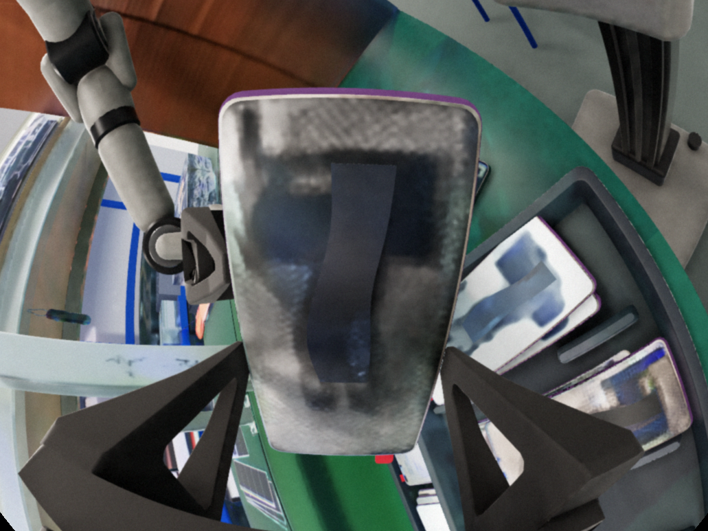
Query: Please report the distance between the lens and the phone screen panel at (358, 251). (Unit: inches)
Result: 3.5 inches
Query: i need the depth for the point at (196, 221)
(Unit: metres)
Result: 0.168 metres
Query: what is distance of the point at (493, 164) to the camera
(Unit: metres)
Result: 0.284 metres
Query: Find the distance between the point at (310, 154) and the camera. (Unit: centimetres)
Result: 7.8 centimetres
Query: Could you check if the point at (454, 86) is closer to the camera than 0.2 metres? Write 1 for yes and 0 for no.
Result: 0
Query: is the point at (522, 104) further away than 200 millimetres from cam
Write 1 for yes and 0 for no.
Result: 1
